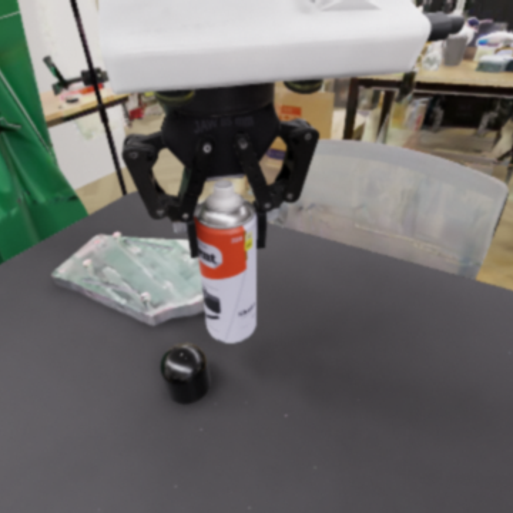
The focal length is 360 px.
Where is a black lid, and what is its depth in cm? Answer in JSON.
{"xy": [178, 365], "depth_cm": 38.1}
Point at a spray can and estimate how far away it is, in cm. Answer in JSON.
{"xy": [230, 284], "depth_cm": 31.3}
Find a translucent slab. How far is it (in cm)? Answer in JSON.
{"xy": [173, 282], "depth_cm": 53.9}
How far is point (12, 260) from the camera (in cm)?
65.1
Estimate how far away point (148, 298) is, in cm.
48.0
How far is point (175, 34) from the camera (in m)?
0.14
